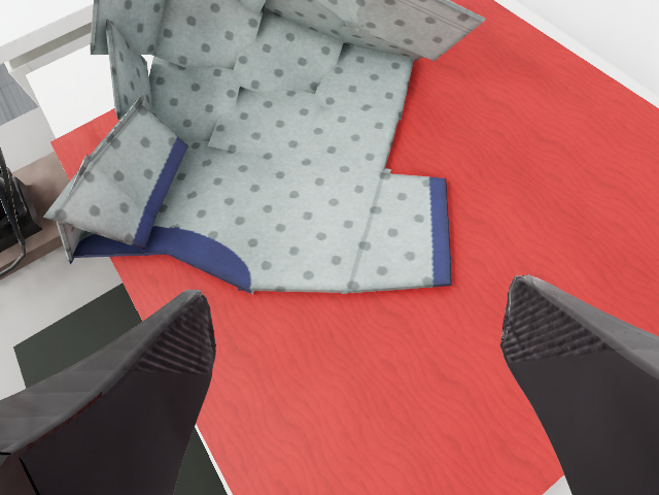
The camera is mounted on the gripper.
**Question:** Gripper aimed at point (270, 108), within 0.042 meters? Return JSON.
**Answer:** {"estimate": false}

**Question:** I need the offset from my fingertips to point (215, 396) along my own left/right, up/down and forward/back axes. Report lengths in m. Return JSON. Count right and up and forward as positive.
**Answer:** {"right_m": -0.092, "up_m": -0.172, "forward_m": 0.151}

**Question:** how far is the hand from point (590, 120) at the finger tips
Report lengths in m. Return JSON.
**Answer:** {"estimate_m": 0.399}

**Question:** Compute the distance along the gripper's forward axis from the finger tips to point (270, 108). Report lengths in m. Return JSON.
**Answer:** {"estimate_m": 0.353}

